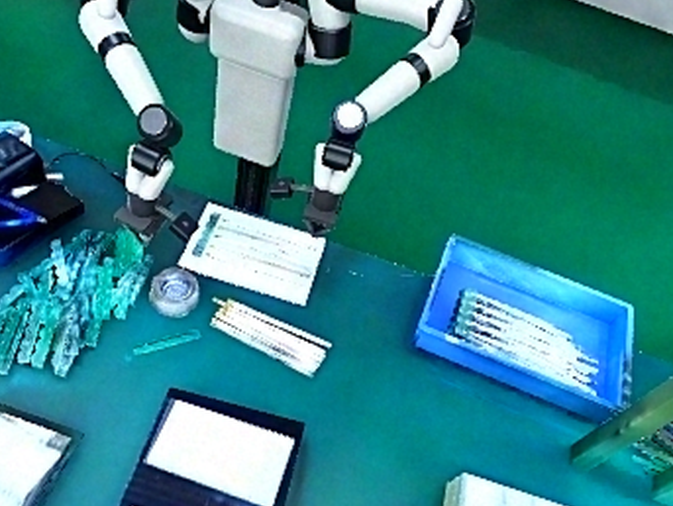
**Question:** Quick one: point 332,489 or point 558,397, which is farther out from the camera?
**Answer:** Point 558,397.

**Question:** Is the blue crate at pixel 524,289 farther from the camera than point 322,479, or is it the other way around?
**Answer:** The blue crate at pixel 524,289.

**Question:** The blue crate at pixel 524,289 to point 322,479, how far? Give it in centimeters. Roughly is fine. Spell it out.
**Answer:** Sixty-nine centimetres.

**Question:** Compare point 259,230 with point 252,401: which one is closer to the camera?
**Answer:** Point 252,401.

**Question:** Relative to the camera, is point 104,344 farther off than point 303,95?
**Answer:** No.

